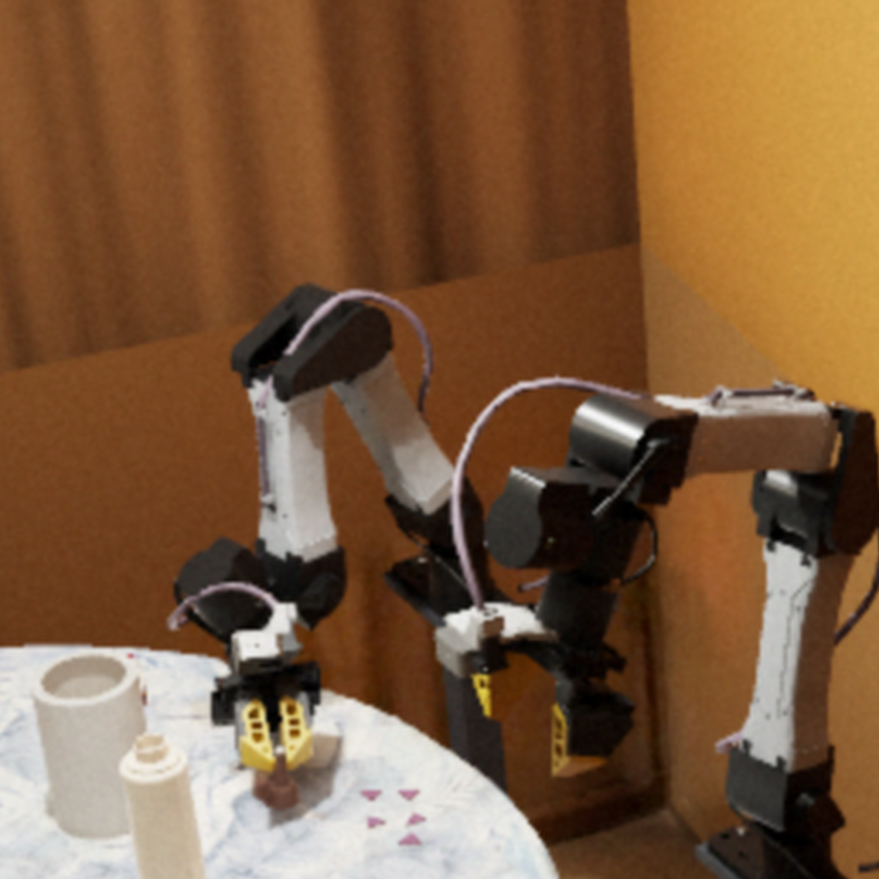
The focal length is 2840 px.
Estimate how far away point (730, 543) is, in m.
3.500
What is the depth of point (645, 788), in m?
3.934
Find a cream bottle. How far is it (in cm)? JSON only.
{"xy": [185, 877], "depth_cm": 243.7}
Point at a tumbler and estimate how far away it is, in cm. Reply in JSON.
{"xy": [100, 703], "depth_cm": 255.1}
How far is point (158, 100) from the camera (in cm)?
319.4
